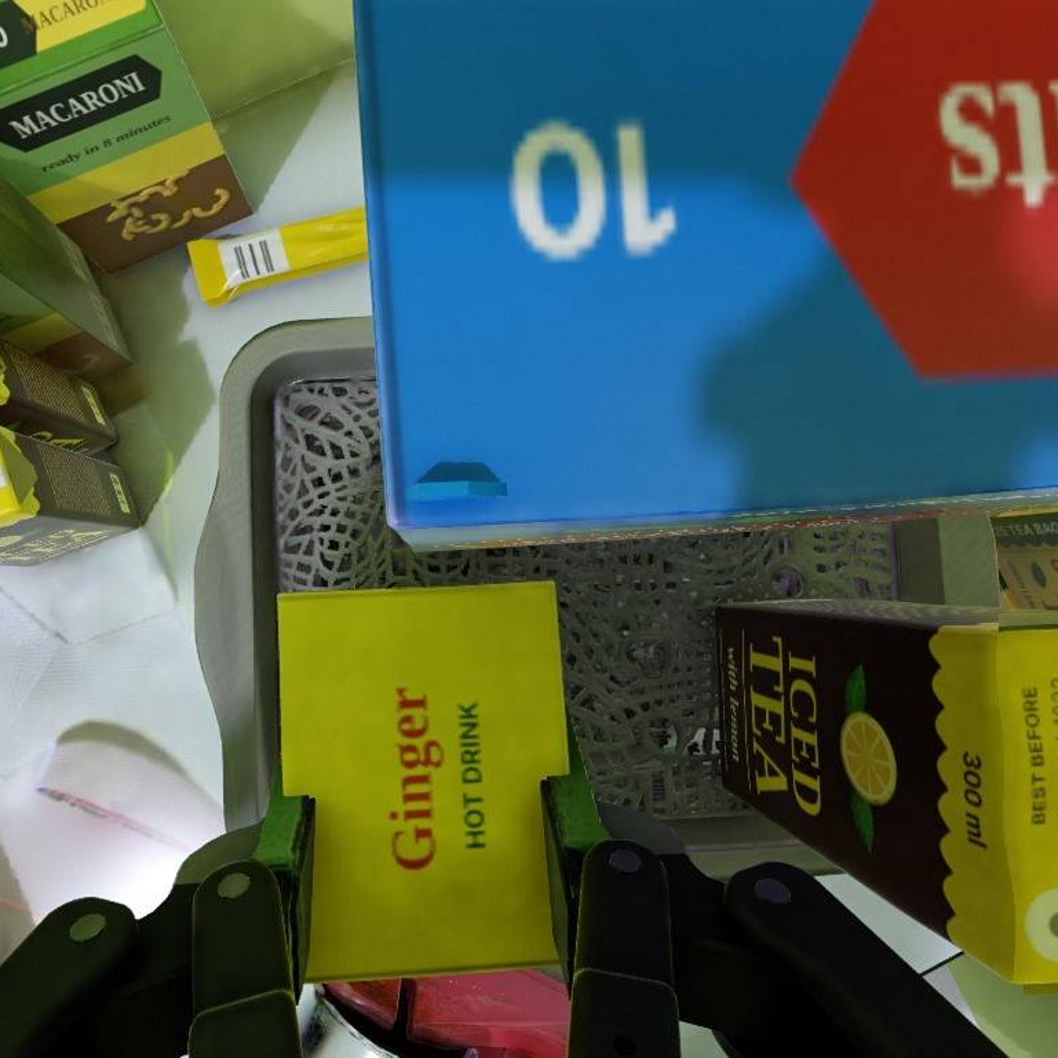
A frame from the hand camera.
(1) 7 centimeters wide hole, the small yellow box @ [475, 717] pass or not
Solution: yes
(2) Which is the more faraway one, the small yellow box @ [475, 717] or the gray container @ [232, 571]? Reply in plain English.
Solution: Looking at the small yellow box @ [475, 717] and the gray container @ [232, 571], the one further back is the gray container.
